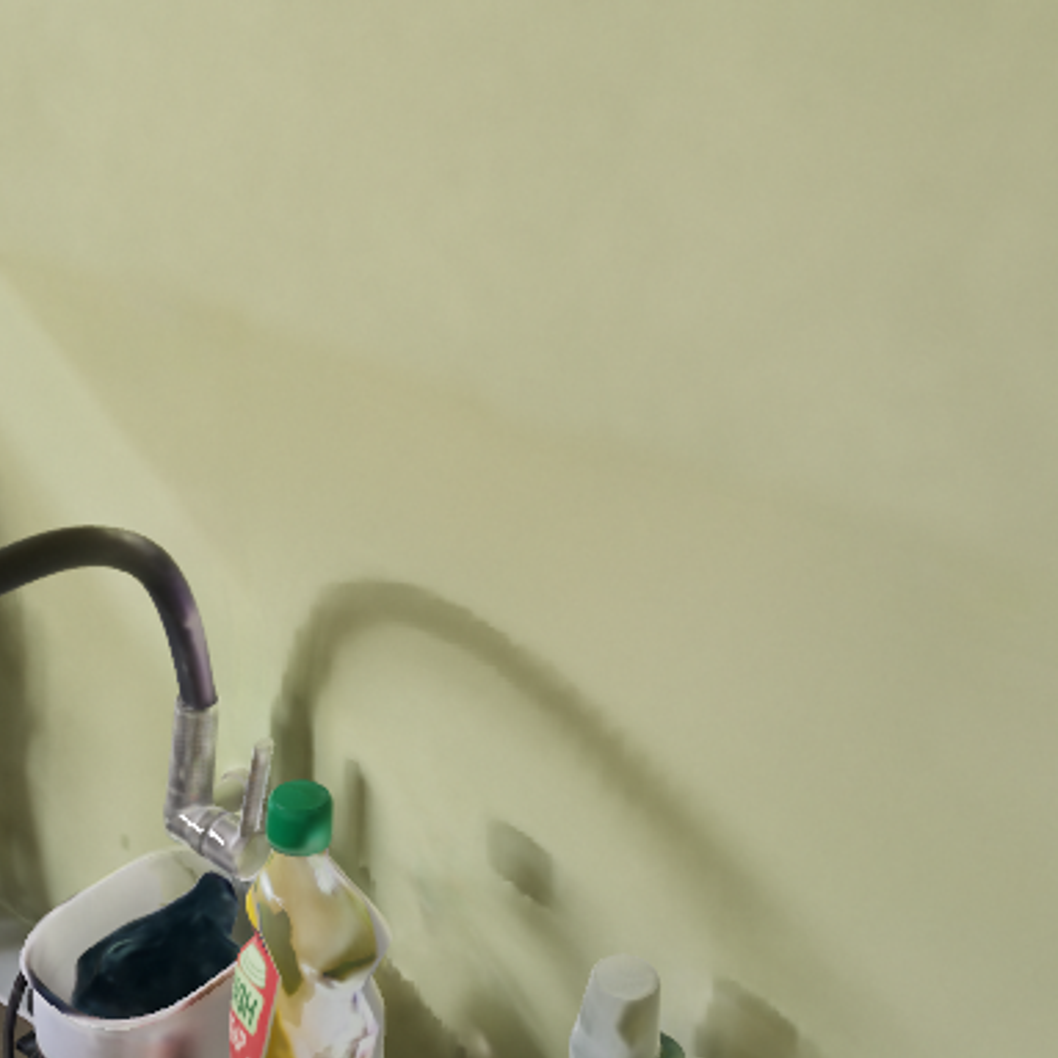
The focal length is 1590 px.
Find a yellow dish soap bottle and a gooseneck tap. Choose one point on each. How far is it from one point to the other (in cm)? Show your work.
Yellow dish soap bottle: at (285, 1012), depth: about 79.8 cm
Gooseneck tap: at (186, 794), depth: about 87.6 cm
Gap across the image: about 11.6 cm
Depth gap = 87.6 - 79.8 = 7.8 cm
Straight-line distance = sqrt(gap across the image^2 + depth gap^2) = sqrt(11.6^2 + 7.8^2) = 14.0 cm
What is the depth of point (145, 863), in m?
0.919
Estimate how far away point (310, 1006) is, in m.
0.795
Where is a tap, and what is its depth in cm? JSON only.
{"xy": [230, 852], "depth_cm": 86.4}
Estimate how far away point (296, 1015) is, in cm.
79.5
